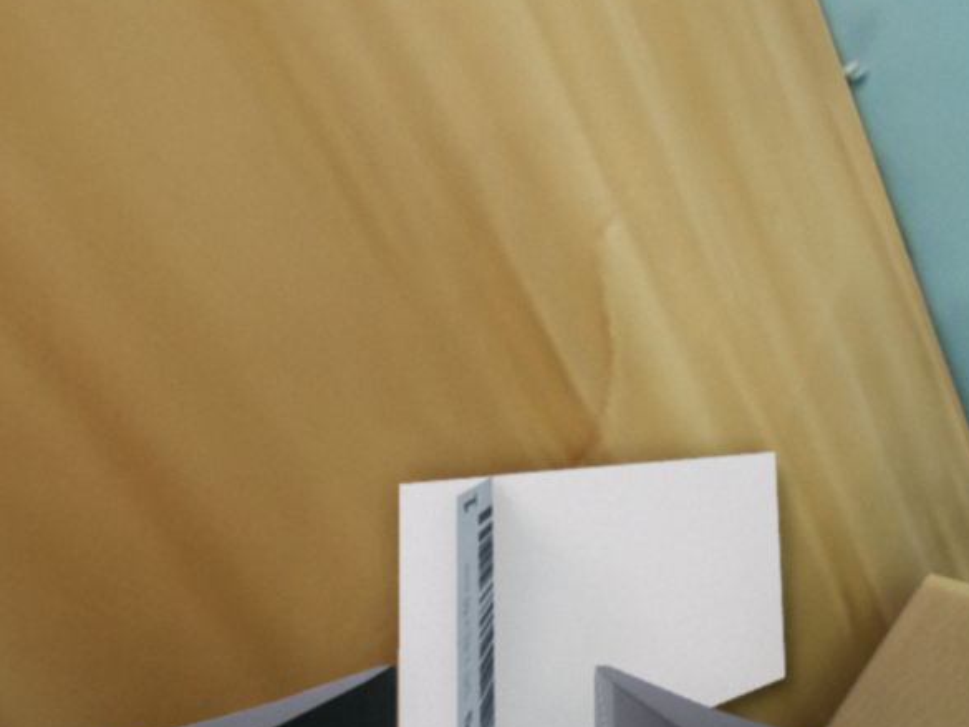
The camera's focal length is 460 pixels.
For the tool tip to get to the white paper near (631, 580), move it 1.4 inches right, 0.1 inches up and 2.0 inches forward.
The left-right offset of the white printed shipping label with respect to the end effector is 0.2 inches left.
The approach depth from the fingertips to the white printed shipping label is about 0.8 inches.
